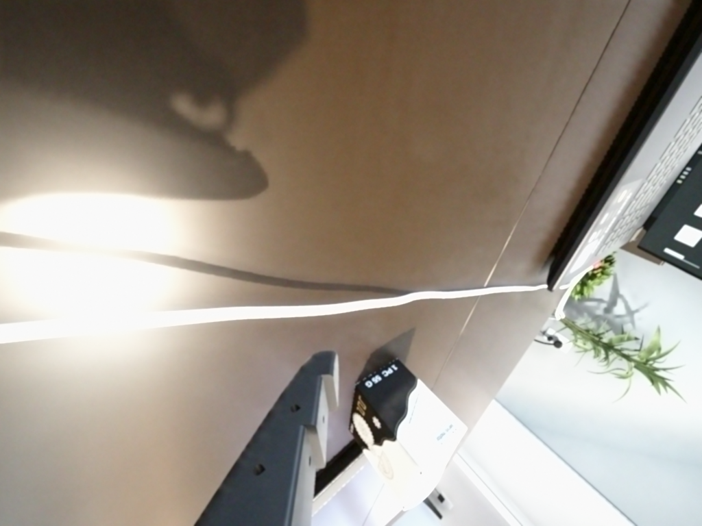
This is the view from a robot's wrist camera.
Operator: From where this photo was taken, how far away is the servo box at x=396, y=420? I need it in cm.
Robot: About 17.6 centimeters.
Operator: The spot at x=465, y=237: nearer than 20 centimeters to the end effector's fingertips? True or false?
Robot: True.
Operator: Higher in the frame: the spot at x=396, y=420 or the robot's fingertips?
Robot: The robot's fingertips.
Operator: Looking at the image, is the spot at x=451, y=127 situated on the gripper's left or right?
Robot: Right.
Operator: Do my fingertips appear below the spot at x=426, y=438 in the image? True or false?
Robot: False.
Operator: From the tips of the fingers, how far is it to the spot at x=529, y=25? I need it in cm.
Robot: About 13.5 centimeters.
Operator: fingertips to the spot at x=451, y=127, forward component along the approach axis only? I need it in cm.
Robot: About 8.6 centimeters.
